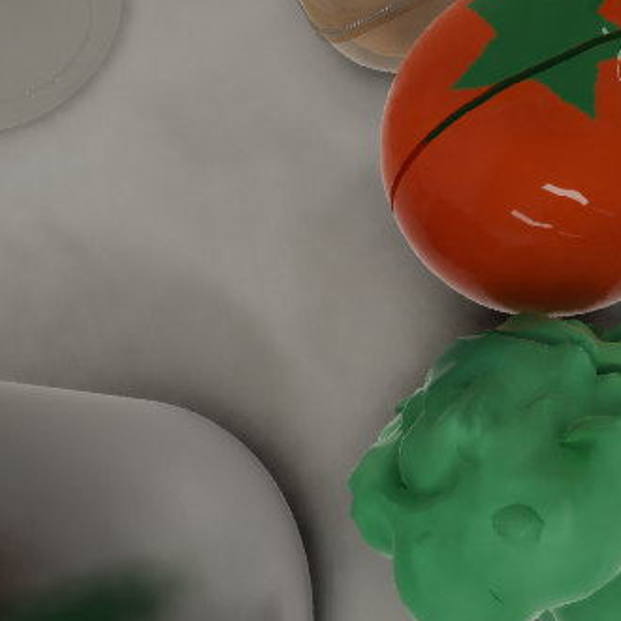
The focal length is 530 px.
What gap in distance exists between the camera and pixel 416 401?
73 mm

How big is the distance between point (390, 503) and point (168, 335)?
0.083 m

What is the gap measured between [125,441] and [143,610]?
0.026 m

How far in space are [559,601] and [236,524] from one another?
0.055 m

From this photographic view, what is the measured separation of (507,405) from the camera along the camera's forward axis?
0.059 metres

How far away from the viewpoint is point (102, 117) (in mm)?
165

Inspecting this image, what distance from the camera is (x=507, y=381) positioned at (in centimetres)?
6.1

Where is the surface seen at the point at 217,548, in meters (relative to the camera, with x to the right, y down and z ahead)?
(-0.011, 0.035, 0.086)

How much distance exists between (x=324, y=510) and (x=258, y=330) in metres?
0.042

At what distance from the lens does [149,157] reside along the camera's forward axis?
6.09 inches

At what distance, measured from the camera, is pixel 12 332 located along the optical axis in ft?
0.511

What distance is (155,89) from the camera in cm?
16.0

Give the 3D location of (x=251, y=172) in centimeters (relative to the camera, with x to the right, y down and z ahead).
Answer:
(-1.0, -3.4, 14.1)

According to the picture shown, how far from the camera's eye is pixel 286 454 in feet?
0.388
